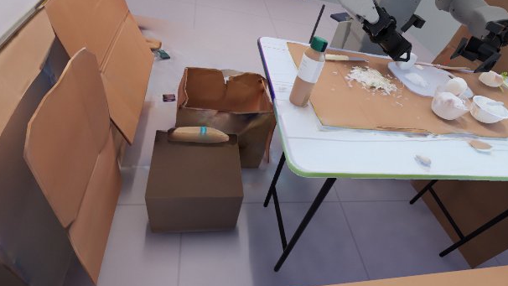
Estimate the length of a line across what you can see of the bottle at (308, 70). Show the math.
True size ≈ 14.2 cm
Endpoints: (296, 106), (316, 51)
Size in pixels = √((316 − 296)² + (106 − 51)²) = 59 px
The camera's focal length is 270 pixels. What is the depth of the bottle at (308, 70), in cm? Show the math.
Distance = focal length × true size ÷ size in pixels = 270 × 14.2 ÷ 59 = 65.0 cm
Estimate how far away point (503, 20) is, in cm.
99.2
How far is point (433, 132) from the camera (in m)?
0.759
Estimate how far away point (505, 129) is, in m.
0.881
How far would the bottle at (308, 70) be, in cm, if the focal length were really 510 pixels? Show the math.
Distance = focal length × true size ÷ size in pixels = 510 × 14.2 ÷ 59 = 122.7 cm
